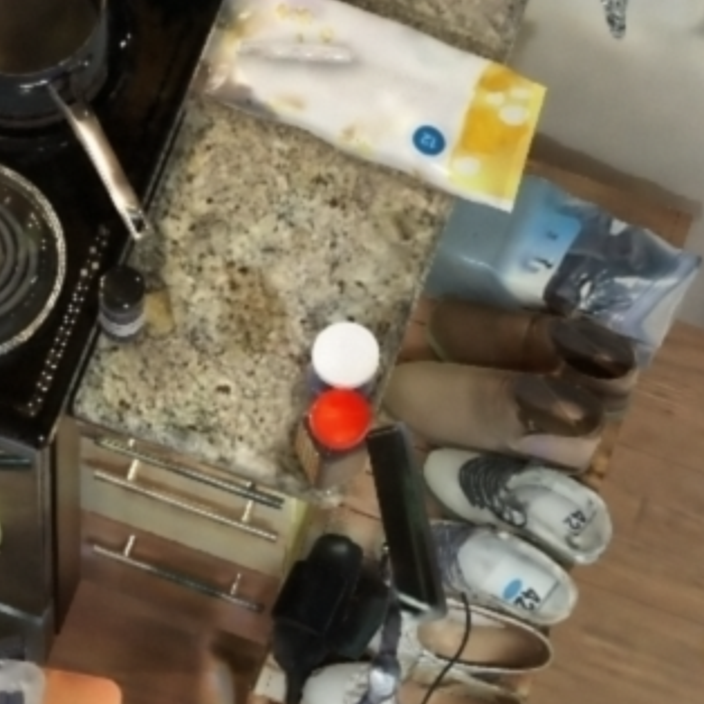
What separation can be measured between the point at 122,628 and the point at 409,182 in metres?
0.928

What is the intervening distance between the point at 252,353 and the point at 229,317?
4.4cm

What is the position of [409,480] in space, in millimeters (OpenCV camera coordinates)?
(51, 114, 3582)

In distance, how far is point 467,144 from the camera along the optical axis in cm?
406.9

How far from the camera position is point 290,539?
14.238 feet

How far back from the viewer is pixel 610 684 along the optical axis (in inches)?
189.88

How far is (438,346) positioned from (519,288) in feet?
0.481

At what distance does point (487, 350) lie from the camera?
4.391m

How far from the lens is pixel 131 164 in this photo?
4023 millimetres

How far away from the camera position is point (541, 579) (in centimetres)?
437.8

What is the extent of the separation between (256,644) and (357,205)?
2.905 feet

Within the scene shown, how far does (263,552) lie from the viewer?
4.356 meters

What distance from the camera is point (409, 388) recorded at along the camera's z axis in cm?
437.3

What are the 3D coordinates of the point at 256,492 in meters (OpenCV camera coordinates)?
(-0.096, 0.141, 4.056)
